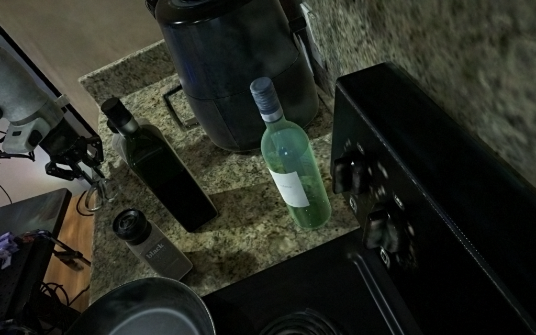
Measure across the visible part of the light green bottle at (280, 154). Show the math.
Physical span ≈ 7.2 cm
Opposite edges: (264, 160), (310, 145)
Span in pixels = √((310 − 264)² + (160 − 145)²) = 48 px
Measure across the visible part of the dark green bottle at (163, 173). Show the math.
Physical span ≈ 7.6 cm
Opposite edges: (146, 186), (182, 160)
Span in pixels = √((182 − 146)² + (186 − 160)²) = 44 px
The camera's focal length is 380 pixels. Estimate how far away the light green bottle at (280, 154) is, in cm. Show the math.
Distance from the camera = focal length × physical span ÷ span in pixels = 380 × 7.2 ÷ 48 = 57.0 cm
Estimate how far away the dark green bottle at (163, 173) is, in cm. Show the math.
Distance from the camera = focal length × physical span ÷ span in pixels = 380 × 7.6 ÷ 44 = 65.6 cm
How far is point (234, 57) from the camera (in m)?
0.691
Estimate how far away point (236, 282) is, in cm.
60.5
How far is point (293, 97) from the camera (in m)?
0.776
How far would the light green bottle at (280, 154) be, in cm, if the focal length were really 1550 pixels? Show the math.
Distance from the camera = focal length × physical span ÷ span in pixels = 1550 × 7.2 ÷ 48 = 232.5 cm
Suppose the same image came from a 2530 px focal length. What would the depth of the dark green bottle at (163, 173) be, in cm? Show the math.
Distance from the camera = focal length × physical span ÷ span in pixels = 2530 × 7.6 ÷ 44 = 437.0 cm
